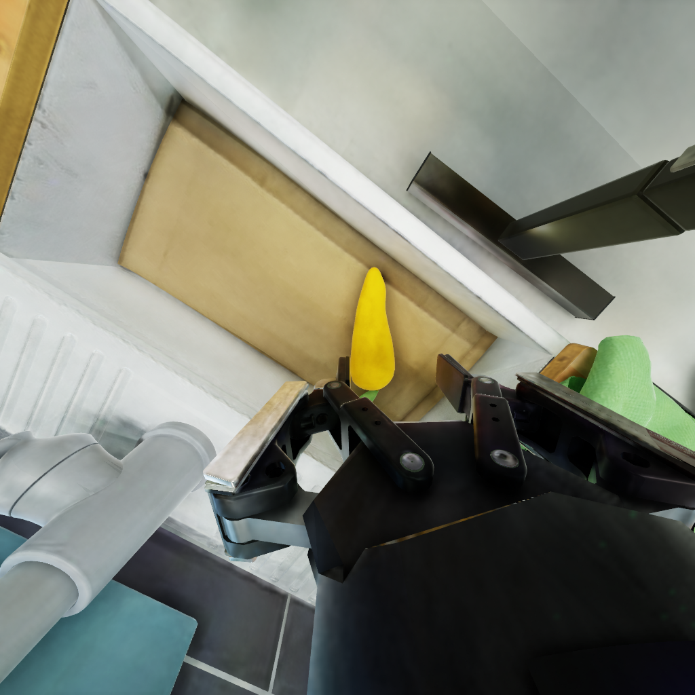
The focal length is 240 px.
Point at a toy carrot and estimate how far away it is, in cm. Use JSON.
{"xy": [370, 315], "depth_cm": 19.8}
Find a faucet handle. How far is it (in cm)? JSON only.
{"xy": [28, 455], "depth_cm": 10.6}
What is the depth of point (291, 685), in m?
0.154
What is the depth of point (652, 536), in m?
0.032
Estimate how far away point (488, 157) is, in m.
0.610
